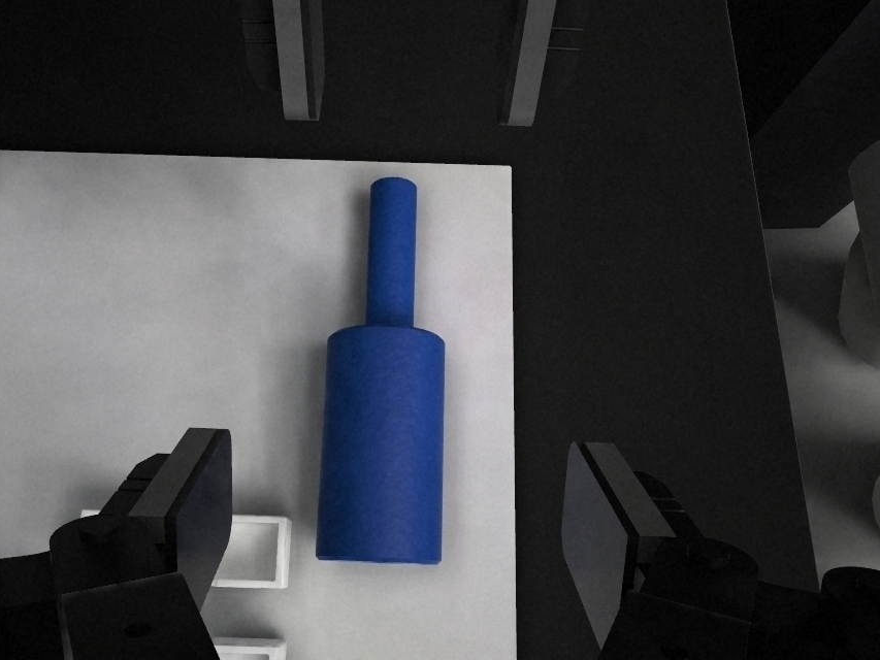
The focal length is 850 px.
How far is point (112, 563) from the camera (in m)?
0.101
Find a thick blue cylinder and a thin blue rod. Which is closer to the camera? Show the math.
Thick blue cylinder: at (366, 502), depth ≈ 20.8 cm
Thin blue rod: at (384, 235), depth ≈ 24.8 cm
Depths: 20.8 < 24.8
Answer: thick blue cylinder
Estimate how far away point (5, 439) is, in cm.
24.5
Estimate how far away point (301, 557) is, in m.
0.236
